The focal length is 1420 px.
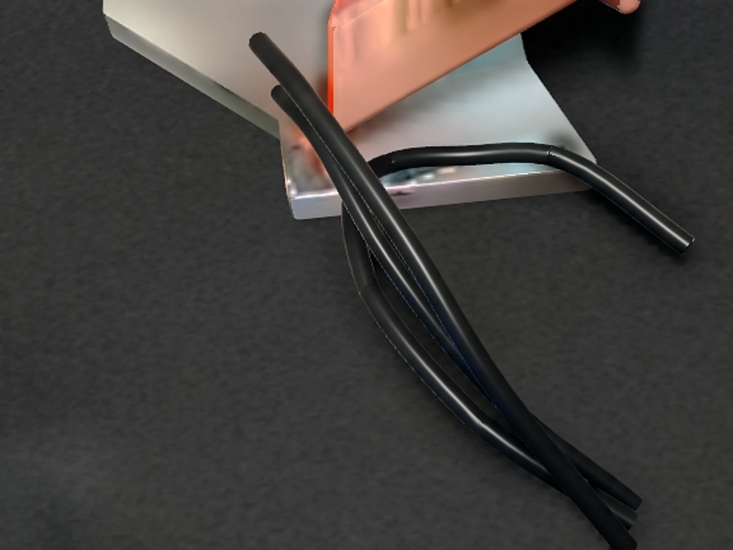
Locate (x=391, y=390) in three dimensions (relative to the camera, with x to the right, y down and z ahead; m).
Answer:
(0.005, 0.025, 0.306)

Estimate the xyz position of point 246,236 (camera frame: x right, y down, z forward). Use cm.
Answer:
(-2.8, -0.9, 32.6)

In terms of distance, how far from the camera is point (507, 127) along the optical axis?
323mm

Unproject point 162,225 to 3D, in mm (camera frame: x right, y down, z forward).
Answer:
(-47, -11, 329)

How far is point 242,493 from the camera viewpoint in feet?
0.974

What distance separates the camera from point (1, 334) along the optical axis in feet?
1.045

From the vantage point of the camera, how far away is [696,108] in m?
0.334

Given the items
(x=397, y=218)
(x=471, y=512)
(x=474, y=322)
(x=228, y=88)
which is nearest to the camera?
(x=397, y=218)

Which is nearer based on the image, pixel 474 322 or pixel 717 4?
pixel 474 322

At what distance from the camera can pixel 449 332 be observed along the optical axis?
269 mm

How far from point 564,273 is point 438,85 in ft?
0.174

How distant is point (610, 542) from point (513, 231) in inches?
3.01

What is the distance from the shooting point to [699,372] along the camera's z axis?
11.93 inches

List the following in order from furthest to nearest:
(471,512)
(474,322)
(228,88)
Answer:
(228,88) > (474,322) > (471,512)

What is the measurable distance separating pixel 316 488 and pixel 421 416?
2.7 centimetres

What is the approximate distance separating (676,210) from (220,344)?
0.107 m

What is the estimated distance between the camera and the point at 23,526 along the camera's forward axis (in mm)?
297

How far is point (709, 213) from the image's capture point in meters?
0.321

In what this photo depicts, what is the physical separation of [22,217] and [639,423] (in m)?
0.149

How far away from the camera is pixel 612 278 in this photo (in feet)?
1.033

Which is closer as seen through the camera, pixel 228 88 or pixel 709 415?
pixel 709 415

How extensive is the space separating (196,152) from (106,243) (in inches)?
1.23

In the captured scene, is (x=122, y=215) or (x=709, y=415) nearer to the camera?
(x=709, y=415)
